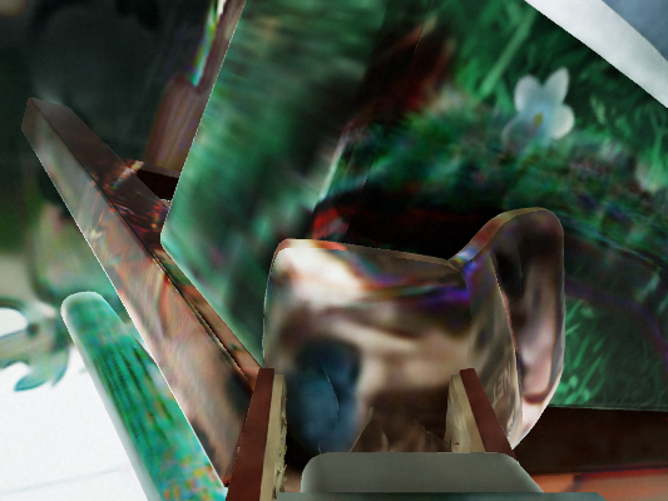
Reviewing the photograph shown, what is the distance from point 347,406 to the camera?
0.139 meters

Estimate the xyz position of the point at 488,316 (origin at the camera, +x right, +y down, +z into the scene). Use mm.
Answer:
(36, 15, 152)

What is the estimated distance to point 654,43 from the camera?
169 mm

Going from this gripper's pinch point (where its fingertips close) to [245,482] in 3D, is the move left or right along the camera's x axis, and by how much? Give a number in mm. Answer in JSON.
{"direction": "left", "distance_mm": 23}

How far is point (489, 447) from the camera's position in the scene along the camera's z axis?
0.120m

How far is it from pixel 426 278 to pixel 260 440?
0.162ft

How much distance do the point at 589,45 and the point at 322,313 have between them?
11.0cm

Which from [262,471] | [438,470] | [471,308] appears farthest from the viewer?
[471,308]

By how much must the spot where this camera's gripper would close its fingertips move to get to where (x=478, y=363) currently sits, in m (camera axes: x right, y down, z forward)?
(0.026, -0.011, 0.000)

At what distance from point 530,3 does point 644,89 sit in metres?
0.063

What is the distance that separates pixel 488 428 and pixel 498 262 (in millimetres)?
55

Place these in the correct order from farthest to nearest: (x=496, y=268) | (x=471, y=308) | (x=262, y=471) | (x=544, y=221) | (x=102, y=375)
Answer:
(x=102, y=375)
(x=544, y=221)
(x=496, y=268)
(x=471, y=308)
(x=262, y=471)

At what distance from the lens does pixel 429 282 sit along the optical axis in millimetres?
141

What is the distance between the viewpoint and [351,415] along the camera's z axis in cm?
13.8

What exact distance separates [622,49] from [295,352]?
0.129 m

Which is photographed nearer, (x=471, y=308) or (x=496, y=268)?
(x=471, y=308)

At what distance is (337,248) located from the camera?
143mm

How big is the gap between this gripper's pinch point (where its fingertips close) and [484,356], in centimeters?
3.1

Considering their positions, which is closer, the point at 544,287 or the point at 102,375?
the point at 544,287

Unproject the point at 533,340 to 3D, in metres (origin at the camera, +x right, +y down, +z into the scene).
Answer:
(0.059, 0.027, 0.192)

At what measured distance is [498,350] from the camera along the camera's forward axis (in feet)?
0.530

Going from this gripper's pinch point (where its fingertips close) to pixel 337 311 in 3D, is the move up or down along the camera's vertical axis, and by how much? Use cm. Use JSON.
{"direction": "up", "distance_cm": 2.4}

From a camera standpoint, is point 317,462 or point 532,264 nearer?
point 317,462

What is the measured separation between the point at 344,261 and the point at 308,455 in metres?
0.042

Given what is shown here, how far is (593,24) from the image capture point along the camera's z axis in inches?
6.91

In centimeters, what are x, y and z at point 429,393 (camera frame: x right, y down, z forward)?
(2.1, 3.2, 14.3)

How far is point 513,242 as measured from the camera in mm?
176
